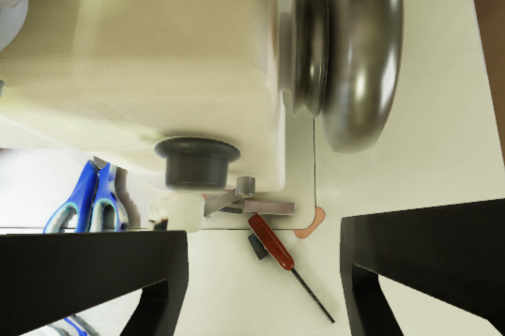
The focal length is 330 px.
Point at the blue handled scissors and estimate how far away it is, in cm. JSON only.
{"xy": [84, 206], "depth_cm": 33.0}
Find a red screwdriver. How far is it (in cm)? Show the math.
Location: (259, 228)
Endpoints: (251, 216), (334, 322)
Size in pixels = √((334 − 251)² + (322 − 216)²) = 135 px
True size ≈ 12.4 cm
Distance from the camera = focal length × true size ÷ size in pixels = 330 × 12.4 ÷ 135 = 30.3 cm
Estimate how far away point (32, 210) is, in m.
0.343
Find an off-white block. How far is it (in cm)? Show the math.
Location: (160, 216)
Endpoints: (148, 223), (255, 194)
Size in pixels = √((255 − 148)² + (223 − 194)²) = 111 px
True size ≈ 9.0 cm
Distance from the camera = focal length × true size ÷ size in pixels = 330 × 9.0 ÷ 111 = 26.8 cm
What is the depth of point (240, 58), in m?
0.138
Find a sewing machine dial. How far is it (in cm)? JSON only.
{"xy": [192, 164], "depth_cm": 19.1}
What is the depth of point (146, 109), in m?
0.156
